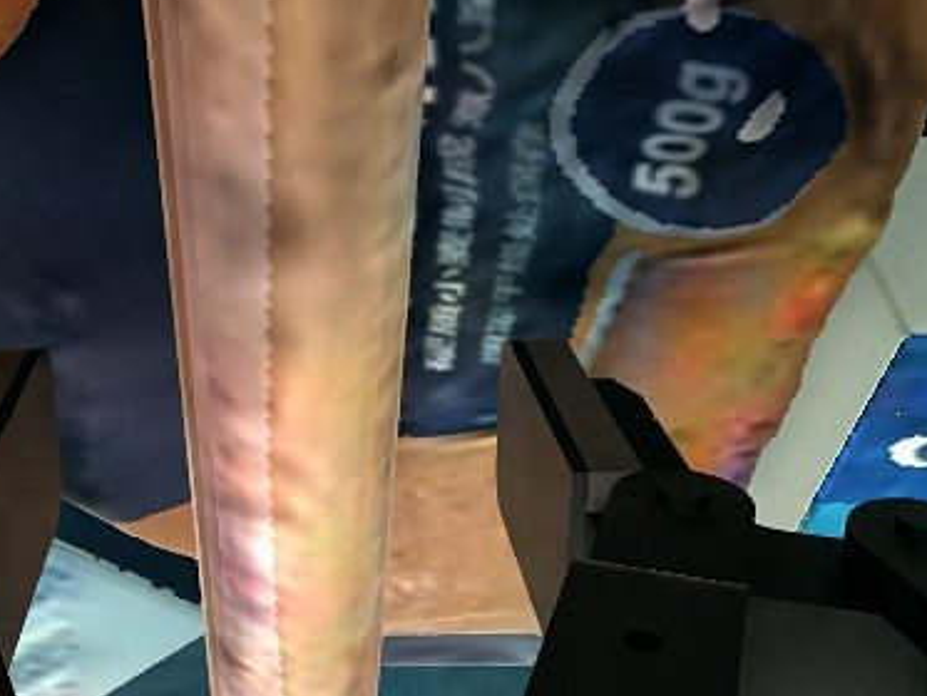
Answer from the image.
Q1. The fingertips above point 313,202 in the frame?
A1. no

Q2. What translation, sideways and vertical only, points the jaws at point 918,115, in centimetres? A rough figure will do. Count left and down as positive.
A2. (-7, -3)

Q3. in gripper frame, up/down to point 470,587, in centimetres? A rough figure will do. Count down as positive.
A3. 5

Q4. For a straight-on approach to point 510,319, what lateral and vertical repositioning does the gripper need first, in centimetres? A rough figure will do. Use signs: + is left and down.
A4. (-3, -1)

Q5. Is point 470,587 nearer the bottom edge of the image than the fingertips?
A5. yes

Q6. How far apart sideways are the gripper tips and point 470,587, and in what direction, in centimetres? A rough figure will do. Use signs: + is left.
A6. -3

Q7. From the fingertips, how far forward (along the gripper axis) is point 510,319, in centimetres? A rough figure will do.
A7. 2

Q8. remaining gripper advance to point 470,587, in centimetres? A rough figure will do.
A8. 4

